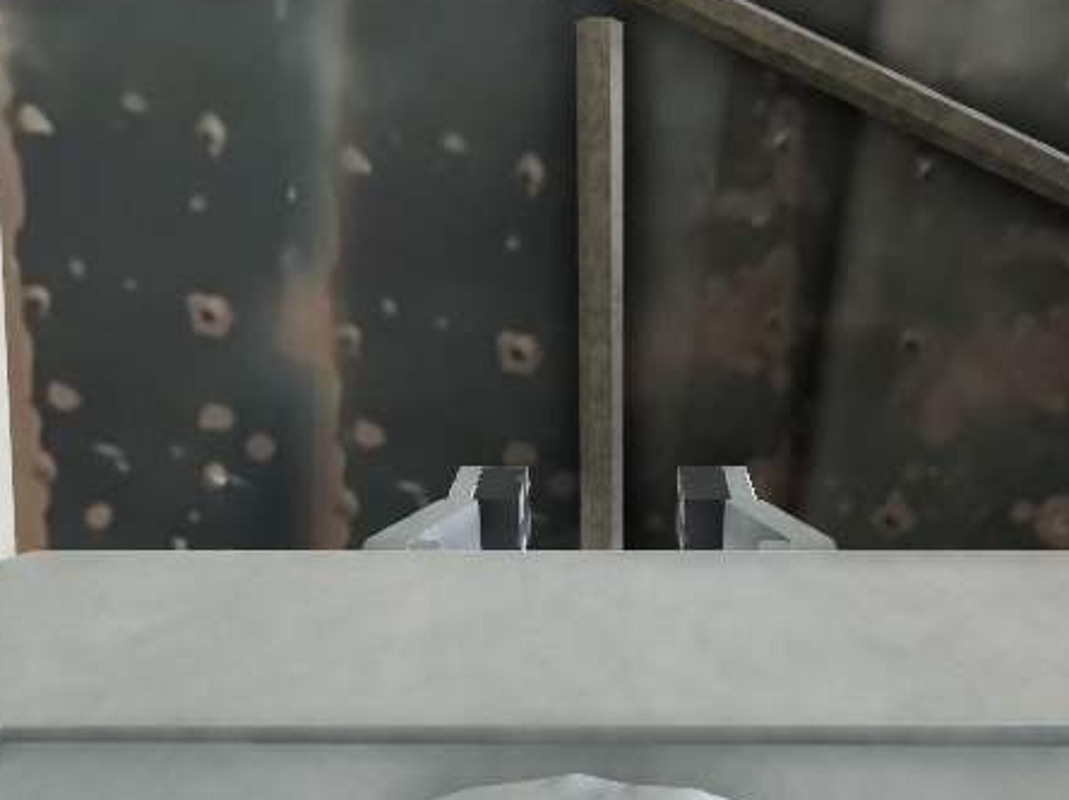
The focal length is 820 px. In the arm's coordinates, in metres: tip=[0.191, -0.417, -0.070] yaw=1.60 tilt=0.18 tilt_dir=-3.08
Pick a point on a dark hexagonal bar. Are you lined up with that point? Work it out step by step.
Dark hexagonal bar: at (606, 70)
Spot straight below the gripper: (604, 480)
Error right in the picture ≈ 0.001 m
Error up in the picture ≈ 0.092 m
Picture right, in the arm's axes = (cos(yaw), sin(yaw)) = (cos(1.60), sin(1.60)) = (-0.029, 1.000)
Picture up, in the arm's axes = (-sin(yaw), cos(yaw)) = (-1.000, -0.029)
Move = error right × picture right + error up × picture up = 0.001 × (-0.029, 1.000) + 0.092 × (-1.000, -0.029) = (-0.092, -0.002) m
New position = tip + move = (0.191, -0.417) + (-0.092, -0.002) = (0.099, -0.419) m
Length of the move = √((-0.092)² + (-0.002)²) = 0.092 m
Lined up (within 0.02 m)? 0.092 ≥ 0.02, so no
